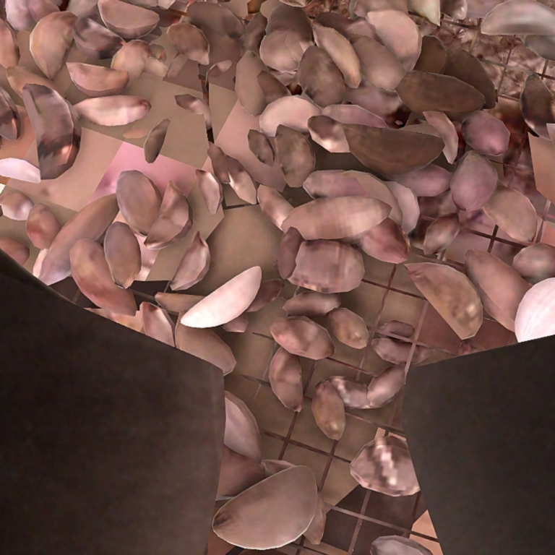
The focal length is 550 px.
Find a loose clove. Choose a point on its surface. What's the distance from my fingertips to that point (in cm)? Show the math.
Where the fingertips would meet: pixel (314, 392), depth ≈ 9.5 cm
Loose clove: pixel (277, 519), depth ≈ 11.8 cm
Forward = object depth − fingertip depth = 11.8 − 9.5 = 2.3 cm
Right of the fingertips ≈ -0.6 cm
Down from the fingertips ≈ 3.2 cm
Distance = √(forward² + right² + down²) = √(2.3² + (-0.6)² + 3.2²) = 4.0 cm
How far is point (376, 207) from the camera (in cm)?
14.6
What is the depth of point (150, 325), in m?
0.142
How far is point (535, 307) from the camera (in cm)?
13.0
